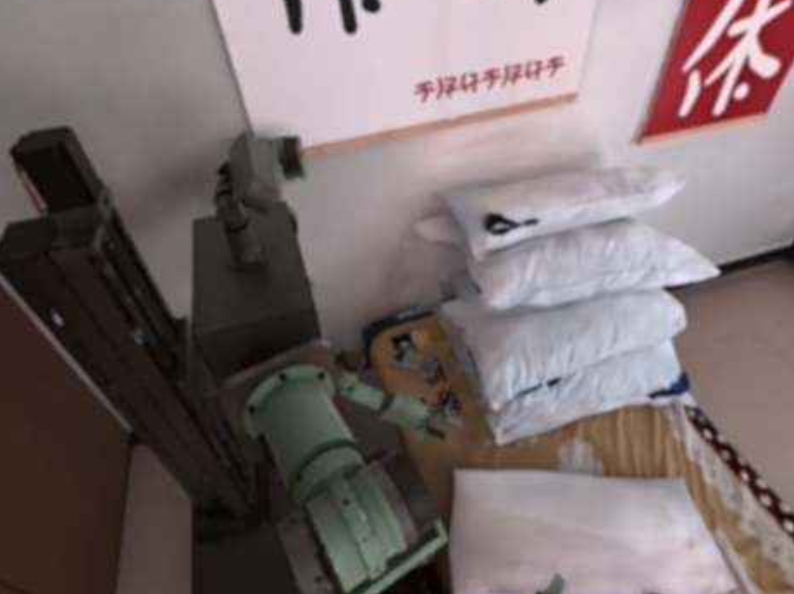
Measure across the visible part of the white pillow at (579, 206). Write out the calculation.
Actual size ≈ 60.4 cm
Endpoints: (461, 225), (676, 192)
Apparent size = √((676 − 461)² + (225 − 192)²) = 218 px
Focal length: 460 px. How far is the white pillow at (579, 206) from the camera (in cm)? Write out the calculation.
Distance from the camera = focal length × actual size ÷ apparent size = 460 × 60.4 ÷ 218 = 127.4 cm
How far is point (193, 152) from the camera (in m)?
1.104
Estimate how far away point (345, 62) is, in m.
1.057
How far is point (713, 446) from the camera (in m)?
1.333
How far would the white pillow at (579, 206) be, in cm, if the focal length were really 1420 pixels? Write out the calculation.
Distance from the camera = focal length × actual size ÷ apparent size = 1420 × 60.4 ÷ 218 = 393.4 cm
